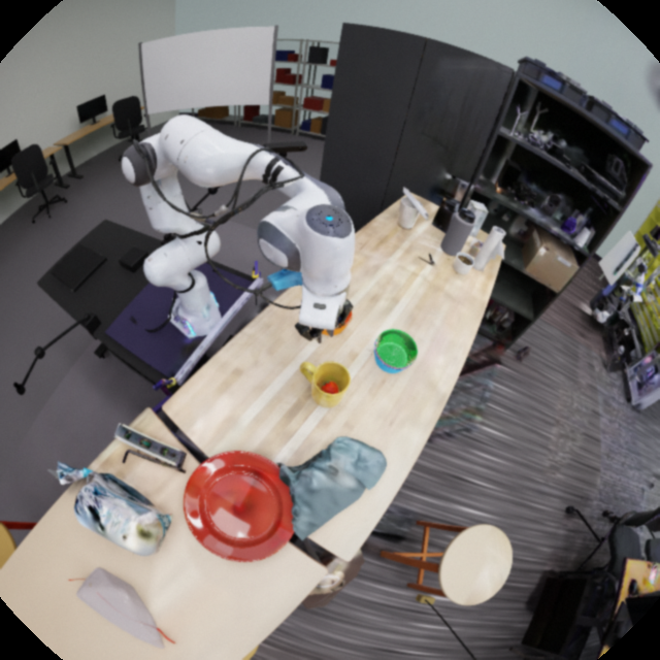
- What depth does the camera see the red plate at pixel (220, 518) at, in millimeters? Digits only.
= 523
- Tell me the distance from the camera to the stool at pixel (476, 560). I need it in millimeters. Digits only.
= 743
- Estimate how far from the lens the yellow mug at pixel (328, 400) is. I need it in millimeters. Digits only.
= 666
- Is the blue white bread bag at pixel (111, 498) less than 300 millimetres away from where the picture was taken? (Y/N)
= N
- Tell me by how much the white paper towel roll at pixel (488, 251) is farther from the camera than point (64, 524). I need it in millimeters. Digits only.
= 627
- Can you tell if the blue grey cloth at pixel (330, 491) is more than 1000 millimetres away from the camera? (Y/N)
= N
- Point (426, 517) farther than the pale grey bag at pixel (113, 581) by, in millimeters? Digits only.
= 1026
